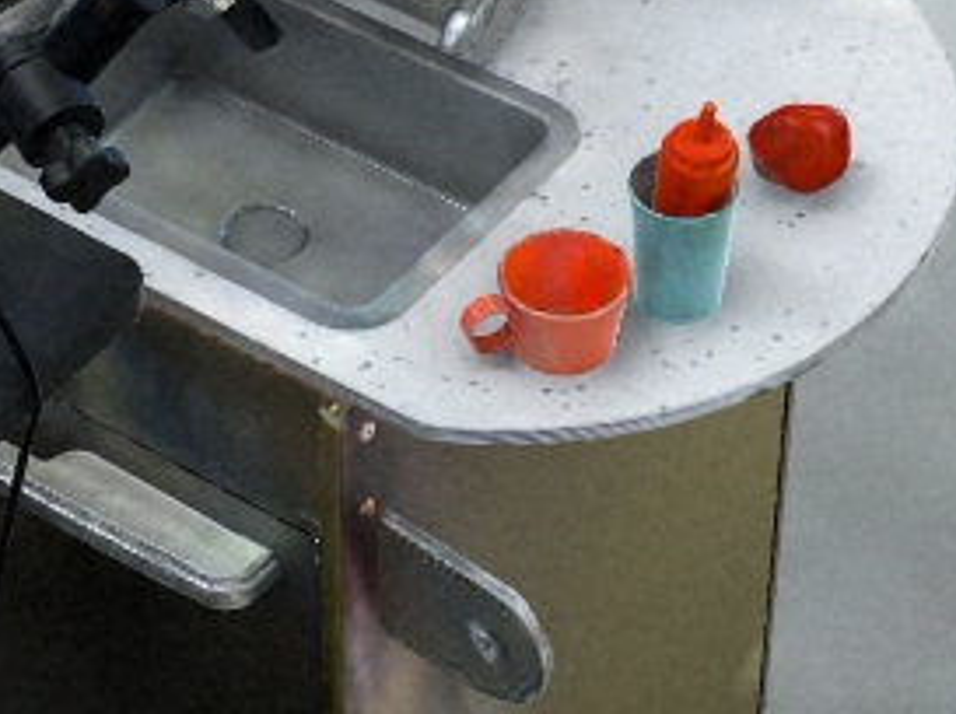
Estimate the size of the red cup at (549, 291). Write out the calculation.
Real size ≈ 6.4 cm
Edge pixels: (526, 367), (570, 227)
Apparent size = √((570 - 526)² + (367 - 227)²) = 147 px
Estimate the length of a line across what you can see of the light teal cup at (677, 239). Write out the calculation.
Real size ≈ 4.3 cm
Edge pixels: (630, 233), (728, 247)
Apparent size = √((728 - 630)² + (247 - 233)²) = 99 px
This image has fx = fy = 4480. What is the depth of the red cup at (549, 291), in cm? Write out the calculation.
Distance from the camera = focal length · real size / apparent size = 4480 · 6.4 / 147 = 195.0 cm
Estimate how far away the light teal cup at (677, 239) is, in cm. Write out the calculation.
Distance from the camera = focal length · real size / apparent size = 4480 · 4.3 / 99 = 194.6 cm
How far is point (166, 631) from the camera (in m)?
2.138
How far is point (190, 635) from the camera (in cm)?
212.6
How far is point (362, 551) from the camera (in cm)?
200.9
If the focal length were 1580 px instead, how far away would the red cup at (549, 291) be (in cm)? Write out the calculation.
Distance from the camera = focal length · real size / apparent size = 1580 · 6.4 / 147 = 68.8 cm
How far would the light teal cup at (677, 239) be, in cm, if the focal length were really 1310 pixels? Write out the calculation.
Distance from the camera = focal length · real size / apparent size = 1310 · 4.3 / 99 = 56.9 cm
